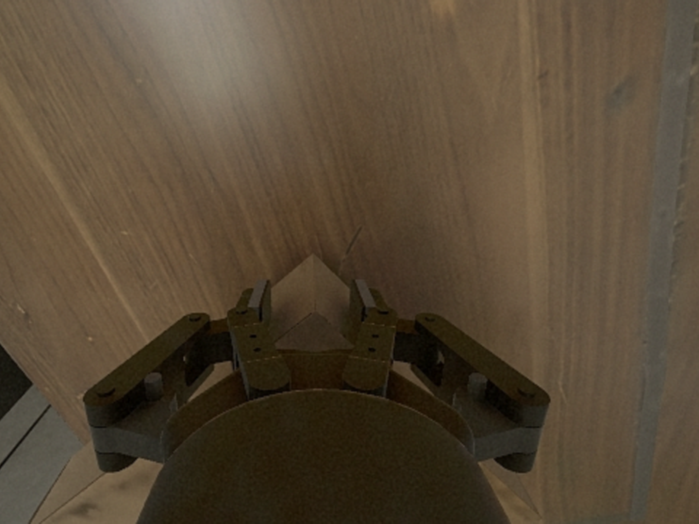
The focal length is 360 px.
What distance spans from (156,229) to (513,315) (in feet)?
0.849

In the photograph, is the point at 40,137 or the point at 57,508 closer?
the point at 40,137

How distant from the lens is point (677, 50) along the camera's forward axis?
0.219 metres

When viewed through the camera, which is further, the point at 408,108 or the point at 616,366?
the point at 616,366

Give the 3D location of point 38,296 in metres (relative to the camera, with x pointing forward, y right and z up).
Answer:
(0.233, -0.221, -0.024)

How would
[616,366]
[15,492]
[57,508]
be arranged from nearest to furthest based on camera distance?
[57,508] < [616,366] < [15,492]

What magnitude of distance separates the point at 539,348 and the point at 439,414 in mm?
233

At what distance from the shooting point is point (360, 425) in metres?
0.061

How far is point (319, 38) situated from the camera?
19.2cm

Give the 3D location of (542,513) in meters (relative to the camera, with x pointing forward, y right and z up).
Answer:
(0.399, 0.192, -0.256)

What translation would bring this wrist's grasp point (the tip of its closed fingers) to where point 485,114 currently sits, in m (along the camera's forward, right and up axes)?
(0.024, 0.098, 0.105)

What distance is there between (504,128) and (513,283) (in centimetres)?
10.7

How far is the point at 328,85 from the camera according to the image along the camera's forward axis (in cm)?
20.2

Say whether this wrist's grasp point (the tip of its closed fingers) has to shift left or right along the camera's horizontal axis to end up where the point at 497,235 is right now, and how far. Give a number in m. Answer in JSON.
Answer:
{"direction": "right", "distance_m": 0.117}

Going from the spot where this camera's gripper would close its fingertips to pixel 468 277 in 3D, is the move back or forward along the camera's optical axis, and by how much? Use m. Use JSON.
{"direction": "forward", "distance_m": 0.071}

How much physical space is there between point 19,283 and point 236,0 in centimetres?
23.2

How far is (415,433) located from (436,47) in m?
0.201

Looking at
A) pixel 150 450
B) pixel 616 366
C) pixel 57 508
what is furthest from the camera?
pixel 616 366

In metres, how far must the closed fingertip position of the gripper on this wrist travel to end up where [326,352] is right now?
0.069

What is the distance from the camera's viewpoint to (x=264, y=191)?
0.729 ft

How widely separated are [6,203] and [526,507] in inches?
14.81

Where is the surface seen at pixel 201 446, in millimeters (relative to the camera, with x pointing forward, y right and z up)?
(61, -26, -32)

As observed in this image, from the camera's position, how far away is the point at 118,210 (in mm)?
215

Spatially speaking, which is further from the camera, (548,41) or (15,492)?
(15,492)

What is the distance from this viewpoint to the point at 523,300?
0.280 meters

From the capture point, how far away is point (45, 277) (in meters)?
0.228

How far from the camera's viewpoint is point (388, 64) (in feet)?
0.662
